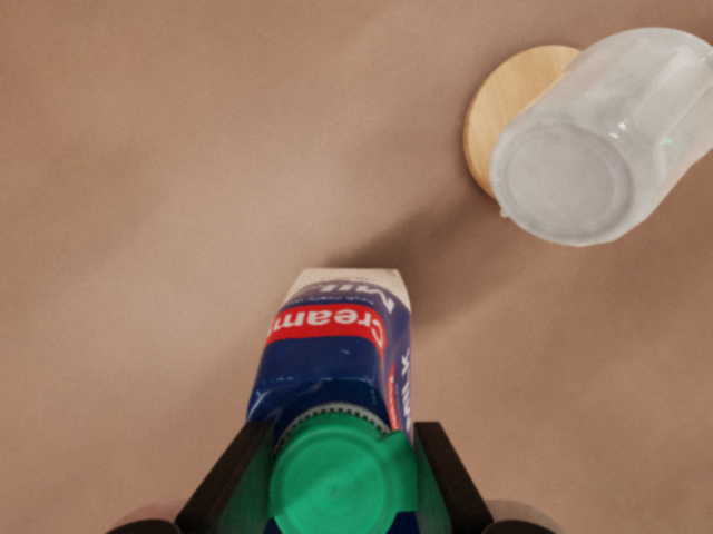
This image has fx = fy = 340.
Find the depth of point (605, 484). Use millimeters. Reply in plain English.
The z-distance from the camera to point (605, 484) is 344 mm.
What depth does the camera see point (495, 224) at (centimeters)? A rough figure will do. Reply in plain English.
From the lens, point (495, 224) is about 30 cm away.
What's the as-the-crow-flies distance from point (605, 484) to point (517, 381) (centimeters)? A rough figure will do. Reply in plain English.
The distance from point (605, 484) to point (517, 381) is 15 cm.
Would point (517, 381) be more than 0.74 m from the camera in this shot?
No.
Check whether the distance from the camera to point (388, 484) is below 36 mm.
No.
